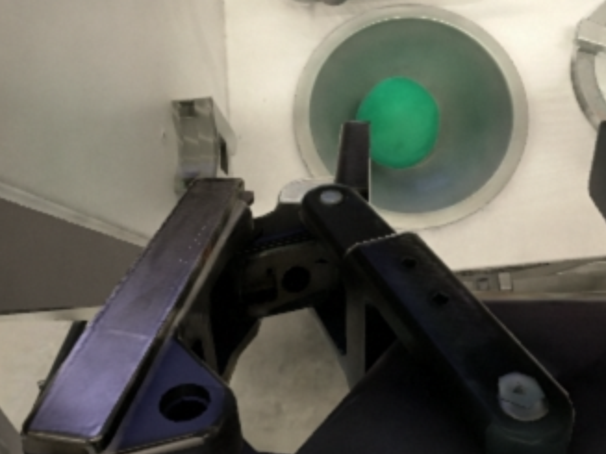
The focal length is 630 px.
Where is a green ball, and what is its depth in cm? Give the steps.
Location: (395, 113)
Edges: (384, 79), (416, 163)
Span in the image = √((416 − 384)² + (163 − 79)²) = 90 px
True span ≈ 6.5 cm
Depth = focal length × true span ÷ span in the image = 630 × 6.5 ÷ 90 = 45.5 cm
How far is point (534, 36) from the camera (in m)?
0.457
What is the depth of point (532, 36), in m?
0.457
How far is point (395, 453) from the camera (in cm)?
7.3
